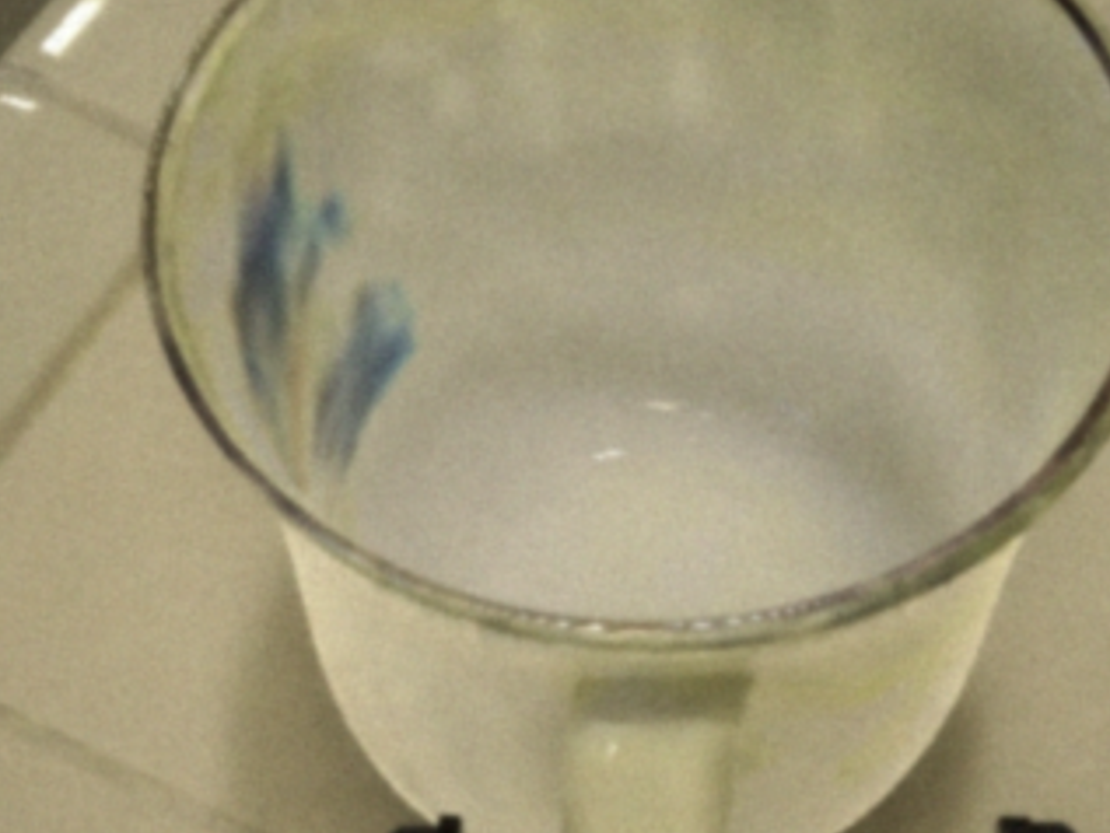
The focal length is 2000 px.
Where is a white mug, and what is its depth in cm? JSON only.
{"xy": [526, 435], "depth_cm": 27.2}
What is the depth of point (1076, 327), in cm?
18.9
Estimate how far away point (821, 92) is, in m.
0.221
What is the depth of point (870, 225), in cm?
23.3
